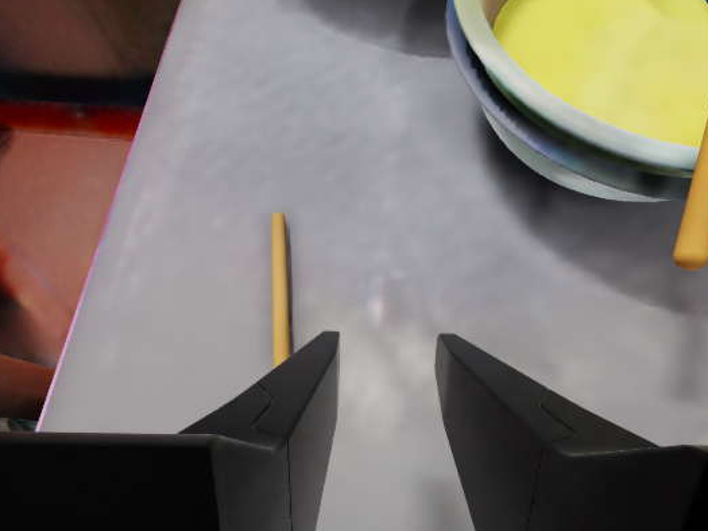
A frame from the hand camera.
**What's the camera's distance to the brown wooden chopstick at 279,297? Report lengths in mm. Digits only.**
187

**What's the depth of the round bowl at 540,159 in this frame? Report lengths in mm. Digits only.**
181

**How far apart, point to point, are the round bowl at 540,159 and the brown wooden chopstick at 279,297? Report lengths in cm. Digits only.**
12.2

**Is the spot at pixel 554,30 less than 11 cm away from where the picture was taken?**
No

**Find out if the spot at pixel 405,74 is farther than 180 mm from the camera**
Yes

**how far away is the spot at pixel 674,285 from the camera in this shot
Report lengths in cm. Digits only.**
19.1

